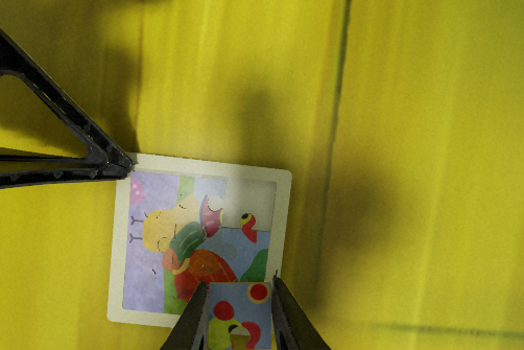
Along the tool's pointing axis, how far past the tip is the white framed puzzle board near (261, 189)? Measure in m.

approximately 0.048m

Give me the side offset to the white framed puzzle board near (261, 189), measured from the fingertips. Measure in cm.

right: 1.4cm

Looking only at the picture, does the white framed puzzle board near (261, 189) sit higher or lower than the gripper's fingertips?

higher

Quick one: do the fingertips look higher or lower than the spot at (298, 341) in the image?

higher

